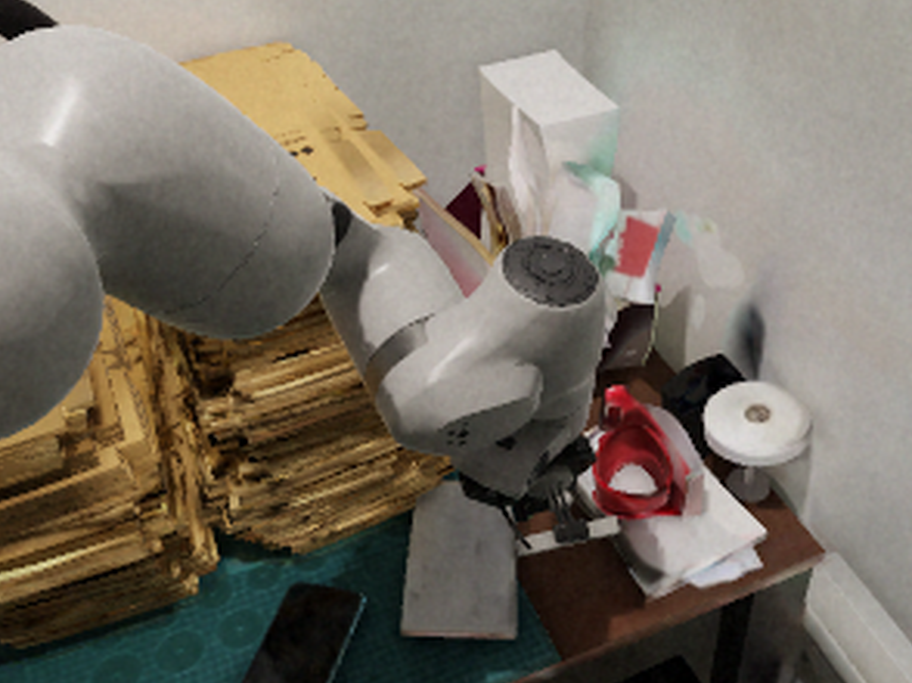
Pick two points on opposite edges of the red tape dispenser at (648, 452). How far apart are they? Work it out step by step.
Actual span ≈ 12.5 cm
Edges: (648, 404), (648, 517)
Span in the image = 517 - 404 = 113 px
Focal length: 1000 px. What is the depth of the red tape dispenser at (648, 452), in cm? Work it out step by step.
Depth = focal length * actual span / span in the image = 1000 * 12.5 / 113 = 110.6 cm
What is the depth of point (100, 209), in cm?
39.8
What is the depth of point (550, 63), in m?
1.195
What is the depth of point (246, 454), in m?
0.984
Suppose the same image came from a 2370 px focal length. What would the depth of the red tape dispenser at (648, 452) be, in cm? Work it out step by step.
Depth = focal length * actual span / span in the image = 2370 * 12.5 / 113 = 262.2 cm
